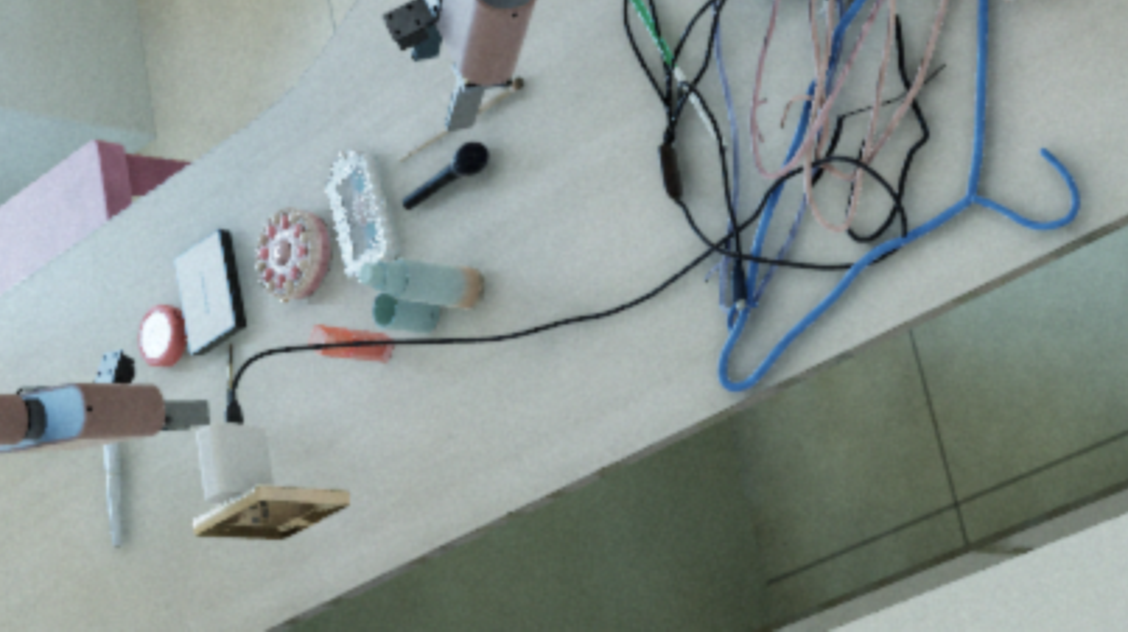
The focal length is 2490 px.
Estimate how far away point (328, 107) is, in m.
2.220
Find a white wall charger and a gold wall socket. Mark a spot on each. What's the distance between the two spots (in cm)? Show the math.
White wall charger: at (225, 479), depth ≈ 182.2 cm
Gold wall socket: at (286, 518), depth ≈ 191.2 cm
Gap across the image ≈ 5.2 cm
Depth gap = 191.2 − 182.2 = 9.0 cm
Straight-line distance = √(gap across the image² + depth gap²) = √(5.2² + 9.0²) = 10.4 cm
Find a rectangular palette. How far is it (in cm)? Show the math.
Location: (214, 261)
Edges: (202, 240), (219, 343)
Size in pixels = √((219 − 202)² + (343 − 240)²) = 104 px
Actual size ≈ 10.1 cm
Distance from the camera = focal length × actual size ÷ size in pixels = 2490 × 10.1 ÷ 104 = 241.8 cm
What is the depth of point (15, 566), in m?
2.465
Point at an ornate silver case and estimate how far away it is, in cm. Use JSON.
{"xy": [370, 227], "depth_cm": 213.5}
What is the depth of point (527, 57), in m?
2.048
